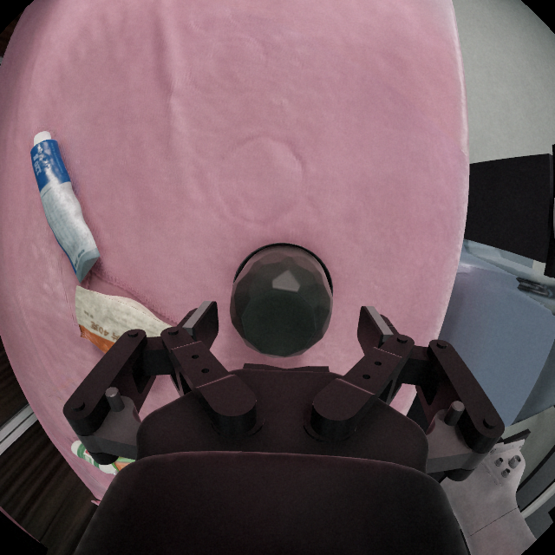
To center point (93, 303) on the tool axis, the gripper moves 0.178 meters to the left and 0.011 meters down.
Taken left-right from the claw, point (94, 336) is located 0.198 meters to the left.
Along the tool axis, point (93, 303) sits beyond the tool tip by 0.025 meters.
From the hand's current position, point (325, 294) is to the right.
